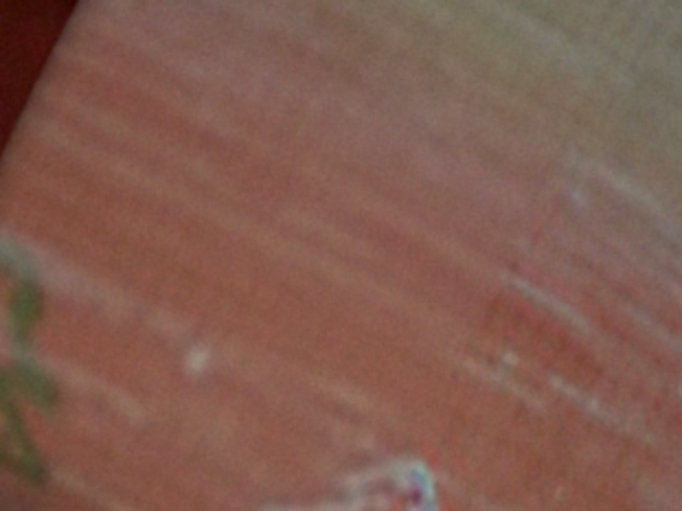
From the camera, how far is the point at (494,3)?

11.1 centimeters

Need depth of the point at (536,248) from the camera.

11.2 centimeters

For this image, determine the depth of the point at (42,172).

10.6 centimeters

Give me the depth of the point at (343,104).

11.0 centimeters

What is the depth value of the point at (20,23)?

57.2 centimeters

